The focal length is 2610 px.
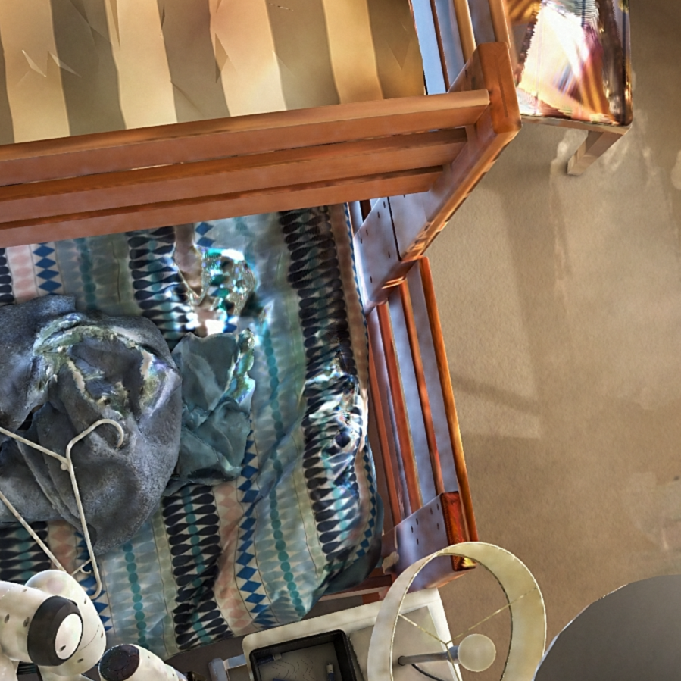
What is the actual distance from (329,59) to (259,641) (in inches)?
45.00

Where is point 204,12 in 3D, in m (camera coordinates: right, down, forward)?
(-0.197, -0.477, 3.799)

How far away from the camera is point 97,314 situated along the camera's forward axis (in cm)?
460.0

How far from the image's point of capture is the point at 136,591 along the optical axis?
4509 mm

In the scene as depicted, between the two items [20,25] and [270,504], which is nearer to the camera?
[20,25]

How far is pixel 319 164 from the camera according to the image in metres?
3.698

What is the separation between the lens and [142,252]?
464.0 cm

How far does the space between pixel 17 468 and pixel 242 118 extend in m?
1.246

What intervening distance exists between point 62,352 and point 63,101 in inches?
34.14

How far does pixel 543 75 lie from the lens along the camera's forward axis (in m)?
5.006

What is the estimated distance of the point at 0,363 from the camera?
449.2cm

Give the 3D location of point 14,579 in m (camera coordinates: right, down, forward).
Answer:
(-0.563, 0.413, 4.514)

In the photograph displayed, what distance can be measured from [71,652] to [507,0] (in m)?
1.759

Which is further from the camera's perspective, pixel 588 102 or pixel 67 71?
pixel 588 102

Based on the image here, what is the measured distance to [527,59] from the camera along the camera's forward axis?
5.007 m

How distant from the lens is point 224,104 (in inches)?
148.84

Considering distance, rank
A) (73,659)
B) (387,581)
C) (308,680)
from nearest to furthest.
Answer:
1. (73,659)
2. (308,680)
3. (387,581)
